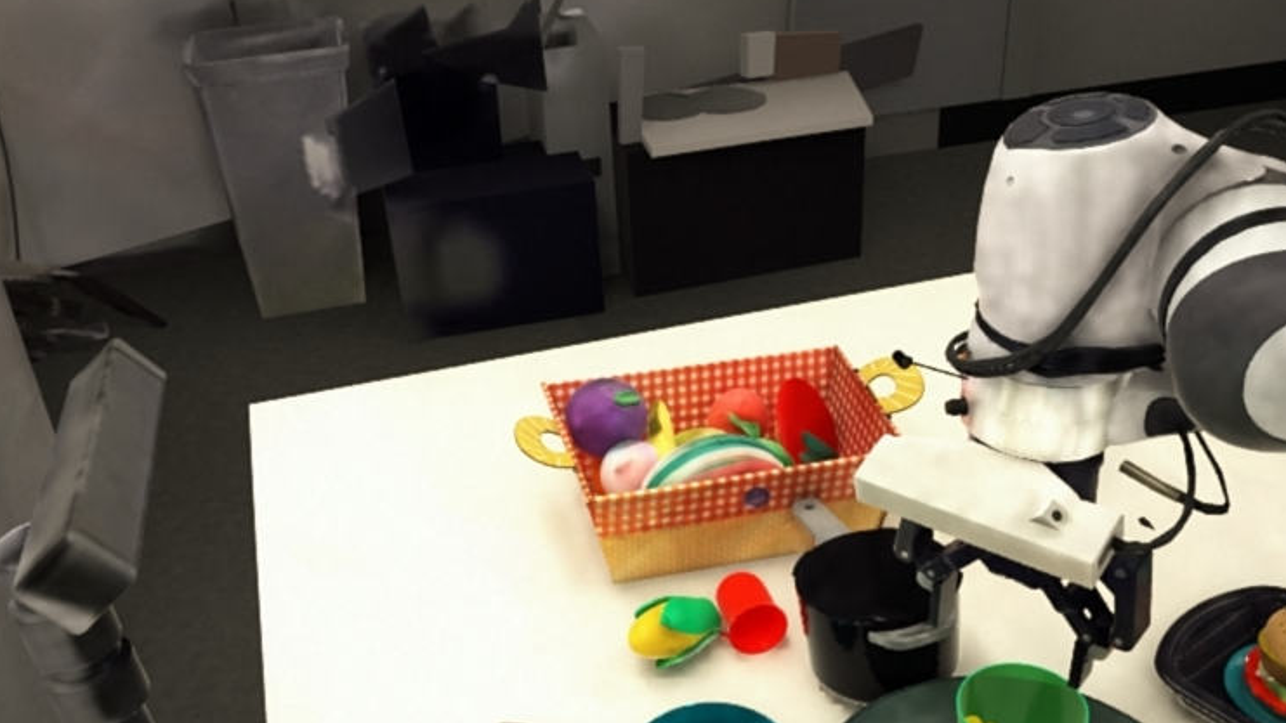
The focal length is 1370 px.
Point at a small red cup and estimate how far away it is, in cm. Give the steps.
Location: (734, 605)
Edges: (722, 581), (770, 649)
Size in the image = √((770 - 722)² + (649 - 581)²) = 83 px
Physical size ≈ 6.2 cm
Distance = focal length × physical size / size in the image = 1370 × 6.2 / 83 = 102.3 cm
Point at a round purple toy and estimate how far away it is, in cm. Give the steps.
Location: (601, 415)
Edges: (569, 432), (642, 397)
Size in the image = √((642 - 569)² + (432 - 397)²) = 81 px
Physical size ≈ 6.7 cm
Distance = focal length × physical size / size in the image = 1370 × 6.7 / 81 = 113.3 cm
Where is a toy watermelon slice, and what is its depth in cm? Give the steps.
Location: (715, 462)
Edges: (652, 466), (770, 448)
Size in the image = √((770 - 652)² + (466 - 448)²) = 119 px
Physical size ≈ 9.4 cm
Distance = focal length × physical size / size in the image = 1370 × 9.4 / 119 = 108.2 cm
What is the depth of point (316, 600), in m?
1.105
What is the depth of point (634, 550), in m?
1.073
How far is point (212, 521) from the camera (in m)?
2.561
